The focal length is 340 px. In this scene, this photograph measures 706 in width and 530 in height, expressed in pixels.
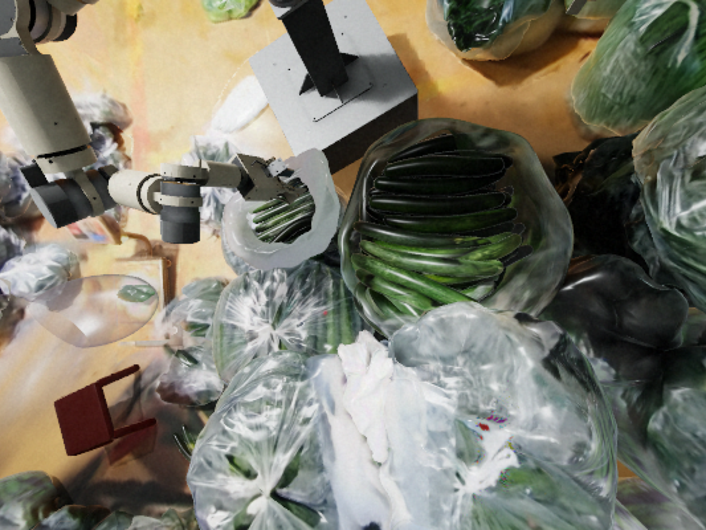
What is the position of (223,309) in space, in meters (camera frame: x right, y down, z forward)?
(-0.411, 0.139, 1.044)

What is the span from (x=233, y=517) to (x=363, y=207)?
2.512 feet

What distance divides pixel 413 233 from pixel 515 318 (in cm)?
26.6

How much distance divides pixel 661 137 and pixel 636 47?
499 millimetres

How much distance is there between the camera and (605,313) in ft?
2.600

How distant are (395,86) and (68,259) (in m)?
1.846

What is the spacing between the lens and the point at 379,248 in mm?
797

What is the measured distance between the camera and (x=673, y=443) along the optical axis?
30.41 inches

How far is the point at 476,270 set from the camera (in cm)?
67.1

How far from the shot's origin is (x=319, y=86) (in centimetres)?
120.4

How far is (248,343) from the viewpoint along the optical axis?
0.971m

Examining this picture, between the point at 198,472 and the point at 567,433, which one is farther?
the point at 198,472

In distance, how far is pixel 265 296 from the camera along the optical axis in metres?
0.992

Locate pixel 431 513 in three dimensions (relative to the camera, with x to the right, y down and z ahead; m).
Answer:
(0.146, 0.472, 0.657)

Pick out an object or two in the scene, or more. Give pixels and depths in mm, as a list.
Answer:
- clear bag (93, 314): 1330 mm
- dark green cucumber (489, 163): 709 mm

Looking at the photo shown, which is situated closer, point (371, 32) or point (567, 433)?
point (567, 433)

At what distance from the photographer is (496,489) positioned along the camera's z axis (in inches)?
24.31

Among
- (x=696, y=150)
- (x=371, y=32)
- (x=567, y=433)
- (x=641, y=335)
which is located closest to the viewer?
(x=567, y=433)
